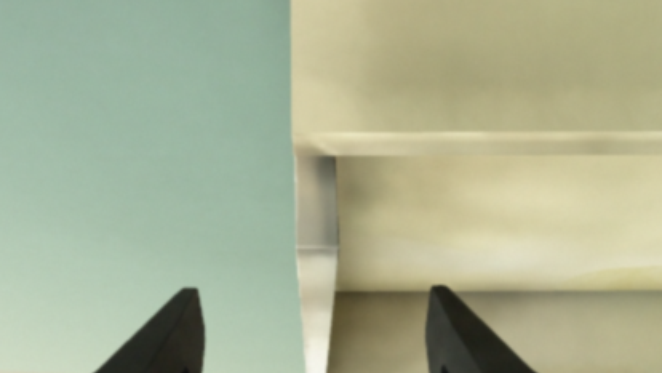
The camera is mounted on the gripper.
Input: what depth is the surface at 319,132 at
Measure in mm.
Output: About 79 mm
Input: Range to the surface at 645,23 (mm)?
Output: About 88 mm
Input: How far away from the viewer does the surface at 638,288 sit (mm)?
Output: About 299 mm
